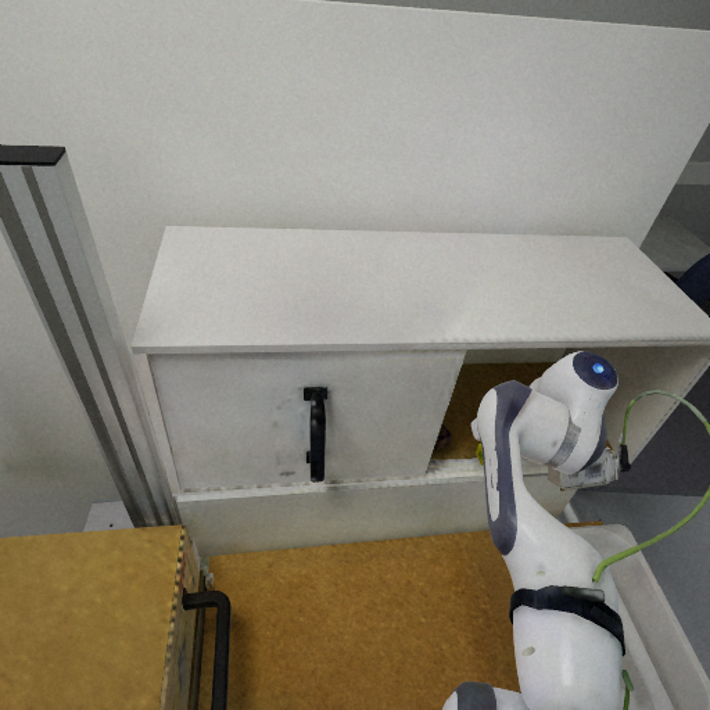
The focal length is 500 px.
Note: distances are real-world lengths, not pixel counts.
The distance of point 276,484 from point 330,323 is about 396 mm.
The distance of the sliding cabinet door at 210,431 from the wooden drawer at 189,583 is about 336 mm.
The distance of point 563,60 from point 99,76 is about 788 mm.
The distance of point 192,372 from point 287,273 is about 244 mm.
